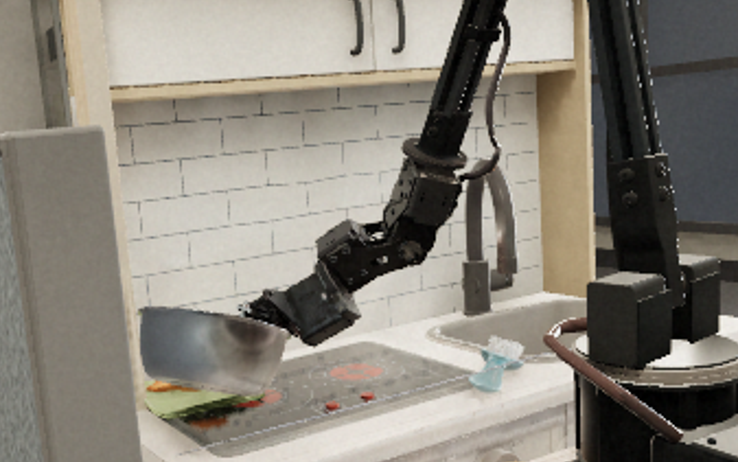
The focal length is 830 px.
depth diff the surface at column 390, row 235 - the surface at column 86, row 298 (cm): 27.8
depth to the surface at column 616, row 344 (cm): 49.3
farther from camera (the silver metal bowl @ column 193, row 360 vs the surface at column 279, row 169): surface at column 279, row 169
